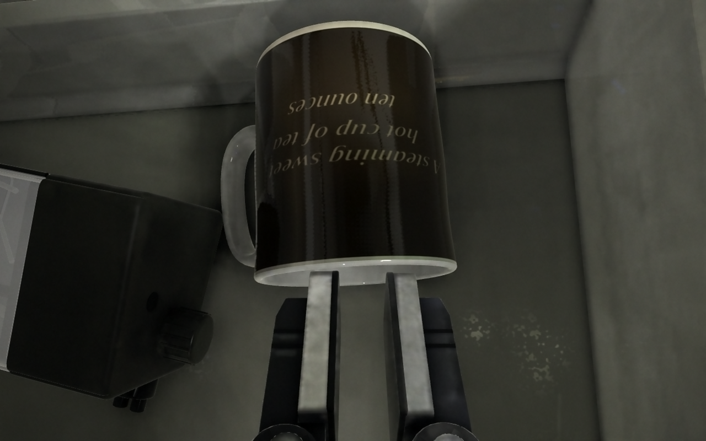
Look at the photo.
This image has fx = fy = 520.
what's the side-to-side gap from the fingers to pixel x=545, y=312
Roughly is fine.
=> Lining my fingers up with pixel x=545, y=312 takes a sideways move of 9 centimeters right.
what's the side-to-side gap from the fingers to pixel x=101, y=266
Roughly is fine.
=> Lining my fingers up with pixel x=101, y=266 takes a sideways move of 10 centimeters left.
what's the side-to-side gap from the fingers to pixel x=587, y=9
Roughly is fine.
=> Lining my fingers up with pixel x=587, y=9 takes a sideways move of 11 centimeters right.
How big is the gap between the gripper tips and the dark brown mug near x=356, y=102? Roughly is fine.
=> The dark brown mug near x=356, y=102 sits 10 centimeters from the gripper's fingertips.
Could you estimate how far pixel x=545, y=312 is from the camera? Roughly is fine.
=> In this image, the depth of pixel x=545, y=312 is roughly 26 centimeters.
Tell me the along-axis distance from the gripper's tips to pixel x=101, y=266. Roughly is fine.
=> Moving straight along its axis, the tool tip reaches the level of pixel x=101, y=266 after 7 centimeters.
